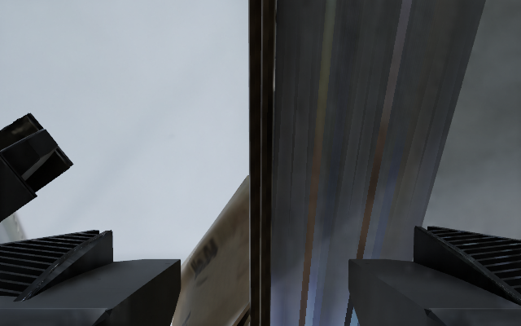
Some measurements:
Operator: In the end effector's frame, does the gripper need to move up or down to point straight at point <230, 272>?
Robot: down
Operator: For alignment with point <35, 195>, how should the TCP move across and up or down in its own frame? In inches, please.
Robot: left: 2.8 in; up: 0.5 in
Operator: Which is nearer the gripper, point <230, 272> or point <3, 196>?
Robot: point <3, 196>
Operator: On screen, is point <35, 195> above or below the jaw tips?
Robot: above
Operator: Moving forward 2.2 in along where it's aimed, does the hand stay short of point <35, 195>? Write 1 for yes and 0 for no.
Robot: 0
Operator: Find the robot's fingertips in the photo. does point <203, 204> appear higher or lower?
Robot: higher
